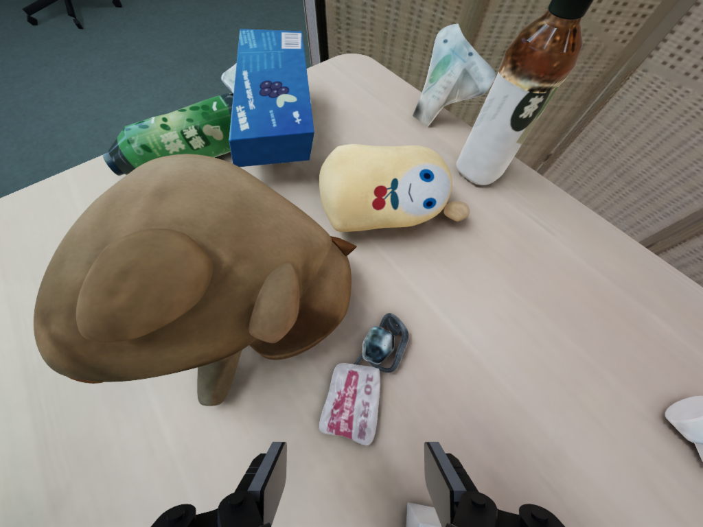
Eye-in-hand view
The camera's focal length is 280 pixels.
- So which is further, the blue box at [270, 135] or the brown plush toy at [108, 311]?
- the blue box
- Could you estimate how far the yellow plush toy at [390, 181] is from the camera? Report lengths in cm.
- approximately 30.2 centimetres
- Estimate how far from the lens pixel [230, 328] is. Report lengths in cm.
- approximately 16.9 centimetres
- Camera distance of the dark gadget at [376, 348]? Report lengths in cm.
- approximately 26.8 centimetres
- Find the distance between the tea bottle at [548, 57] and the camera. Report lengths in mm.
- approximately 246 millimetres
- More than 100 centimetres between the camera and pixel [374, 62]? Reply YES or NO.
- NO
